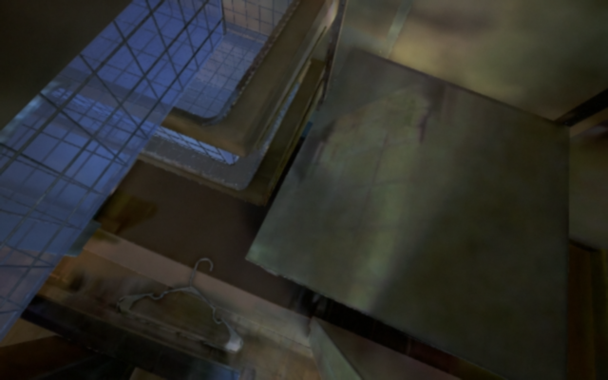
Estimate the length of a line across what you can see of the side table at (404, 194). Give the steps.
Real size ≈ 54.4 cm
Edges: (300, 149), (568, 266)
Apparent size = √((568 - 300)² + (266 - 149)²) = 292 px
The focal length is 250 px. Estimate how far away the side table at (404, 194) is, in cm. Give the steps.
Distance from the camera = focal length × real size / apparent size = 250 × 54.4 / 292 = 46.6 cm
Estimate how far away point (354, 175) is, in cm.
48.7
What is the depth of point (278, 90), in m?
0.350
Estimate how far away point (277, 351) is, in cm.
80.9
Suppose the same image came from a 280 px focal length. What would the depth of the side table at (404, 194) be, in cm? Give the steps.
Distance from the camera = focal length × real size / apparent size = 280 × 54.4 / 292 = 52.2 cm
